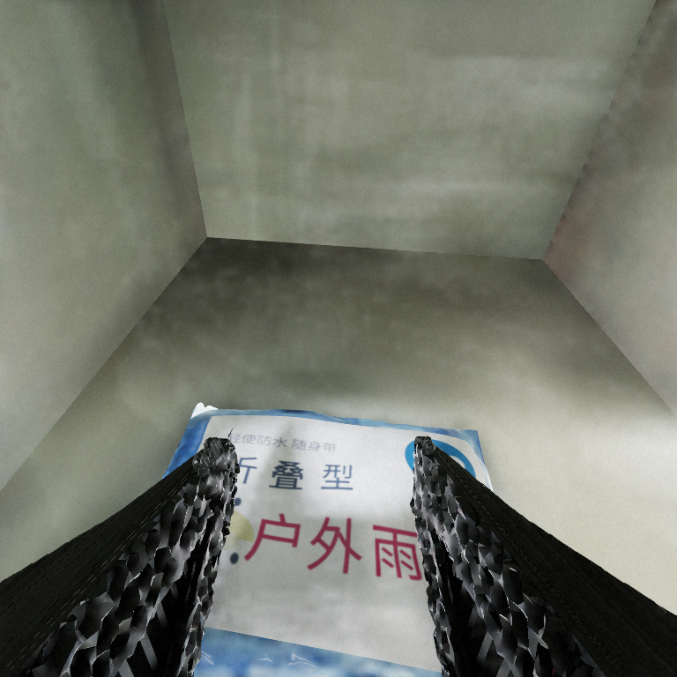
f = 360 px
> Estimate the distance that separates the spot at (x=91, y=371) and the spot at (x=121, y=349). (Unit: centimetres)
around 2.1 centimetres
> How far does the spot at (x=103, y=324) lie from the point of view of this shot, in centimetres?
around 18.6 centimetres
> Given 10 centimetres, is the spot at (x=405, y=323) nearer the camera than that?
no
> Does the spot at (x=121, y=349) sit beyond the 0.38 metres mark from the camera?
no
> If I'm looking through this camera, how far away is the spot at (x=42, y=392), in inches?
around 5.9 inches
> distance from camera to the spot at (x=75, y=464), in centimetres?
around 14.4 centimetres
